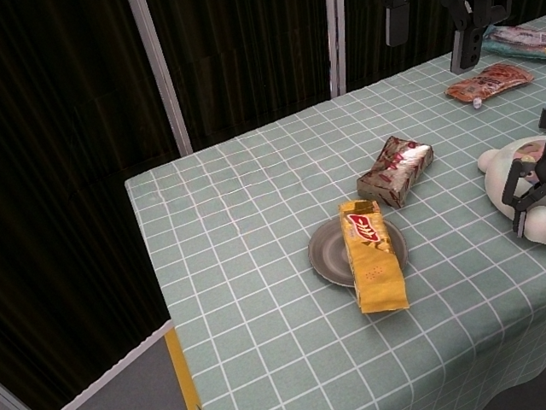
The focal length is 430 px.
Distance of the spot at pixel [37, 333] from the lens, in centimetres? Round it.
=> 101
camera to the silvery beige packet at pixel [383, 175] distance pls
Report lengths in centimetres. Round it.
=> 69
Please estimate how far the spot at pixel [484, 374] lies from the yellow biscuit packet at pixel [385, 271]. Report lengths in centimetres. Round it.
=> 22
